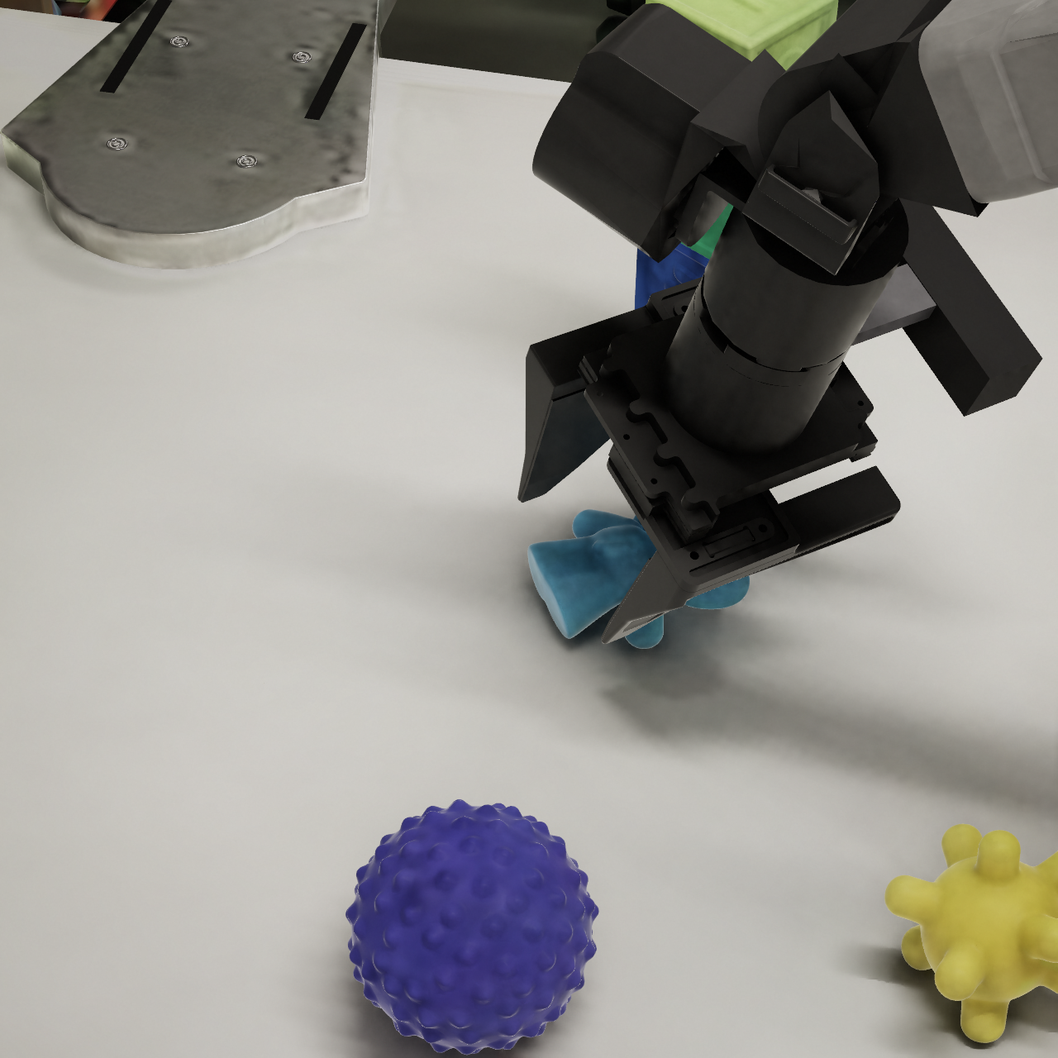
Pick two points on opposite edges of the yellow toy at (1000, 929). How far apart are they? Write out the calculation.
Actual span ≈ 5.6 cm
Edges: (945, 861), (1048, 988)
Apparent span = √((1048 - 945)² + (988 - 861)²) = 164 px
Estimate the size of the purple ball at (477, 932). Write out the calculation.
Actual span ≈ 8.4 cm
Edges: (385, 834), (558, 1017)
Apparent span = √((558 - 385)² + (1017 - 834)²) = 252 px
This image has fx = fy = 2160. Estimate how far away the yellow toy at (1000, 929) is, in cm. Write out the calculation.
Depth = focal length · actual span / apparent span = 2160 · 5.6 / 164 = 73.8 cm
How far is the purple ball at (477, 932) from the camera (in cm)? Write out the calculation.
Depth = focal length · actual span / apparent span = 2160 · 8.4 / 252 = 72.0 cm
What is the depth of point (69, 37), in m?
1.208
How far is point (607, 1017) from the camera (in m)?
0.762
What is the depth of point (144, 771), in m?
0.838
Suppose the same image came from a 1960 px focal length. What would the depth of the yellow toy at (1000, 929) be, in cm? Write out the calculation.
Depth = focal length · actual span / apparent span = 1960 · 5.6 / 164 = 66.9 cm
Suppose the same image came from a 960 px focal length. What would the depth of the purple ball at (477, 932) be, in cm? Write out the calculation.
Depth = focal length · actual span / apparent span = 960 · 8.4 / 252 = 32.0 cm
